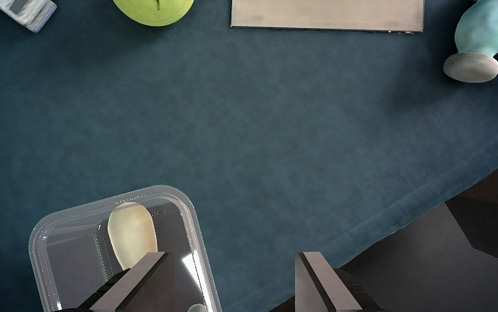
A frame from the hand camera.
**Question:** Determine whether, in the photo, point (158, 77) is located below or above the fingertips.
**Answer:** above

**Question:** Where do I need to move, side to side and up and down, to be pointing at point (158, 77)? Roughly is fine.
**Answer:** left 7cm and up 10cm

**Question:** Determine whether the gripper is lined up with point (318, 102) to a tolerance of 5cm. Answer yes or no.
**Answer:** no

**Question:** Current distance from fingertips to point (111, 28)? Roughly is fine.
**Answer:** 25cm

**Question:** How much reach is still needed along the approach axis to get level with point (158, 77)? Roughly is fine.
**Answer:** 17cm

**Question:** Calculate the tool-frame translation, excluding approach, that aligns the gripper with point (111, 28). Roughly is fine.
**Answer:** left 11cm and up 14cm

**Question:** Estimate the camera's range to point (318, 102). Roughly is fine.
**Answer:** 26cm

